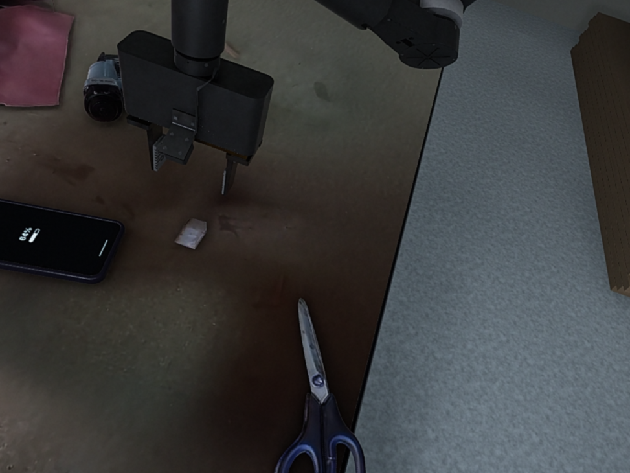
Along the viewing direction, how far away is the black smartphone seen at column 19, row 240 (m)? Tell me briefly. Maybe 0.502 metres.
is the camera less than 0.23 metres away from the scissors seen at column 316, row 429
True or false? False
Along the viewing direction, how far away is the small flat scrap seen at column 191, row 229 (m)? Tell me briefly. Somewhere near 0.563 metres.
Taking depth into account, what's the distance between the black smartphone seen at column 19, row 240 and the small flat scrap seen at column 191, row 229 (m)? Tell me briefly. Close to 0.174 metres.
Depth to the point at column 98, row 230, please. (Unit: m) Tell me briefly. It's 0.530 metres away.
